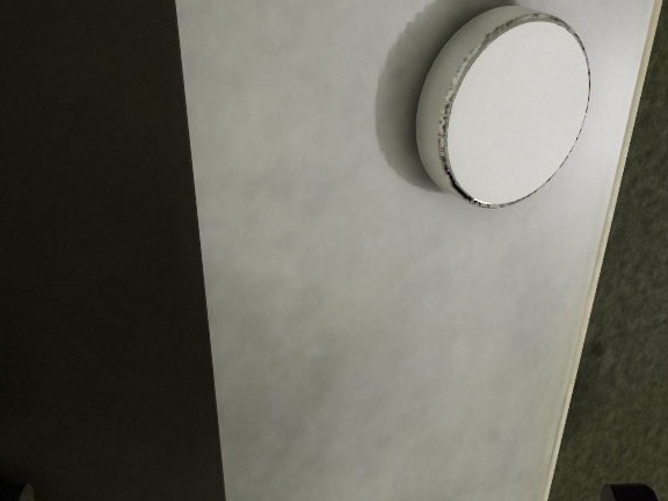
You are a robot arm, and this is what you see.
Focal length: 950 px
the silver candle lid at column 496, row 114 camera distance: 29.2 cm
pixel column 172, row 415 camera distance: 15.4 cm
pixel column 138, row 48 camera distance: 12.6 cm
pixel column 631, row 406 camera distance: 130.8 cm
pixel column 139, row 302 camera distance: 14.2 cm
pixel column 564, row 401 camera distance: 40.0 cm
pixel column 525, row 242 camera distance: 34.5 cm
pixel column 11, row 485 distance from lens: 14.0 cm
